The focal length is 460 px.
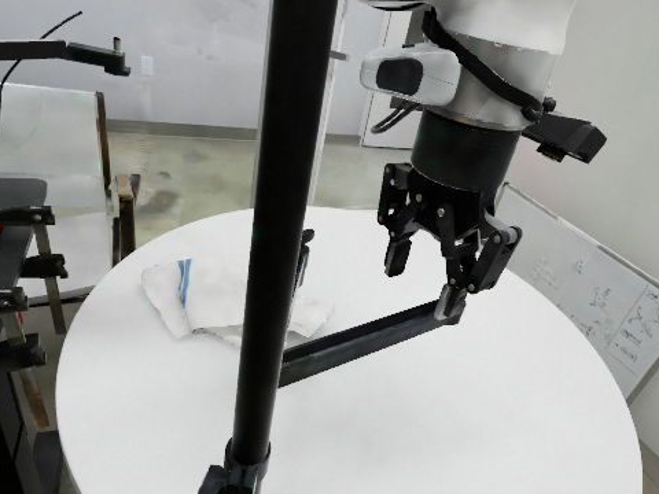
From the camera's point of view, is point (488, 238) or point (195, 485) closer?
point (488, 238)

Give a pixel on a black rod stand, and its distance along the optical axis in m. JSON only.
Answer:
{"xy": [258, 371], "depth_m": 0.298}

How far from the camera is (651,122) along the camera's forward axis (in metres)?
1.430

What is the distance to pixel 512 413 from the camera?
0.686 meters

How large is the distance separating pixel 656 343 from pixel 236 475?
5.137ft

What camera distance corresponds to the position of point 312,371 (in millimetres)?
391

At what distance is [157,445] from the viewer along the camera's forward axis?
0.559 metres

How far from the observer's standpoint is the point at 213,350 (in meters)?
0.699

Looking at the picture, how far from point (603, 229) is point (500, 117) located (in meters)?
1.568

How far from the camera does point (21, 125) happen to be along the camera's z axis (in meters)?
1.352

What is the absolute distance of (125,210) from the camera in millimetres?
1279

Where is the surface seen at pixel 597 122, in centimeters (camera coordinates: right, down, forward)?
(96.0, -44.4, 160.5)

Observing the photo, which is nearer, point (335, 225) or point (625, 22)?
point (335, 225)

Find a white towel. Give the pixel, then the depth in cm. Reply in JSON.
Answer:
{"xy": [218, 310], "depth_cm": 71.9}

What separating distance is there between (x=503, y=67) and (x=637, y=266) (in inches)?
60.34

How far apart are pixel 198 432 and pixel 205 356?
12.9 centimetres

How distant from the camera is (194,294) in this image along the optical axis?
0.743 m

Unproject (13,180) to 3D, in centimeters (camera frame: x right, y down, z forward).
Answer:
(-55.8, -11.8, 85.7)

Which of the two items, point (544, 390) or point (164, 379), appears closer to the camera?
point (164, 379)
